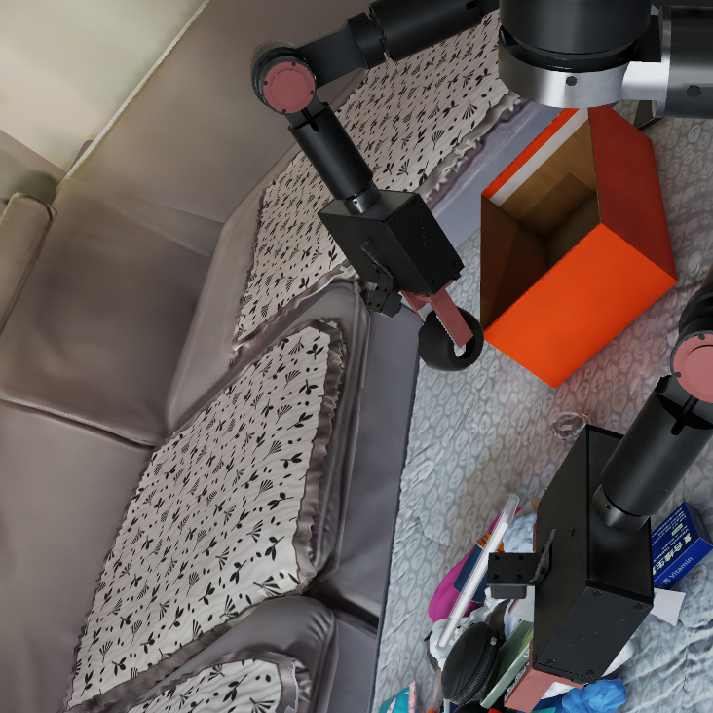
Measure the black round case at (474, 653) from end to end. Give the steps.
Actual size ≈ 7.5 cm
Endpoints: (451, 702), (489, 625)
Apparent size = √((489 - 451)² + (702 - 625)²) = 86 px
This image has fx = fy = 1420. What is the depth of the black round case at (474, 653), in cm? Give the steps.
Depth = focal length × actual size / apparent size = 1420 × 7.5 / 86 = 123.8 cm
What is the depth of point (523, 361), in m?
1.50
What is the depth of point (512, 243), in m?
1.68
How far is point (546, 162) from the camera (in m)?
1.68
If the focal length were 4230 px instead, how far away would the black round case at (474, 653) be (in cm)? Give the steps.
Depth = focal length × actual size / apparent size = 4230 × 7.5 / 86 = 368.9 cm
